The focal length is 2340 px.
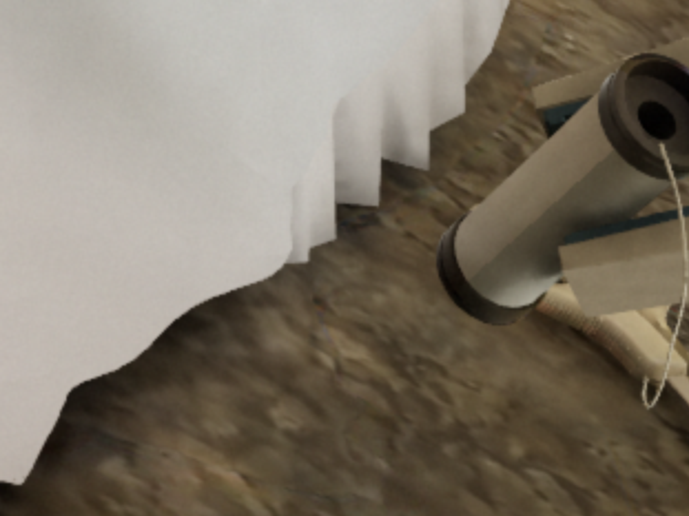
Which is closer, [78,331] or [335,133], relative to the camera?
[78,331]

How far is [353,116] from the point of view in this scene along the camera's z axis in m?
0.46

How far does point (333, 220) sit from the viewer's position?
0.47 m

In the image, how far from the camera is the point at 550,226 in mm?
376

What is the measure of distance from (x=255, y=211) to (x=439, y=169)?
0.13m

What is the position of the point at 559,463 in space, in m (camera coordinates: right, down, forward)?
(0.041, 0.040, 0.451)

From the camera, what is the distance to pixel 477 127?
1.847 ft

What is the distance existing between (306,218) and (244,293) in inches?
0.74

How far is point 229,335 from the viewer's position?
0.43 meters

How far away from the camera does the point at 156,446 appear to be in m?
0.39

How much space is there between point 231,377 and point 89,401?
35mm

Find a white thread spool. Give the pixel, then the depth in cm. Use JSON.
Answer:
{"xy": [648, 94], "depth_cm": 36.5}

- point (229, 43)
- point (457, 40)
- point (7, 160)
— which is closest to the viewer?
point (7, 160)

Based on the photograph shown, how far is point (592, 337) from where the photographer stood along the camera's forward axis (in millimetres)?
500

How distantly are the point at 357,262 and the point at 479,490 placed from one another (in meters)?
0.07

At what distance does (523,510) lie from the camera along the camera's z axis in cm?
43.1

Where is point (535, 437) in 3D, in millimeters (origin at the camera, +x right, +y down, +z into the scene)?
(37, 35, 455)

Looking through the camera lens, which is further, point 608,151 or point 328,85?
point 328,85
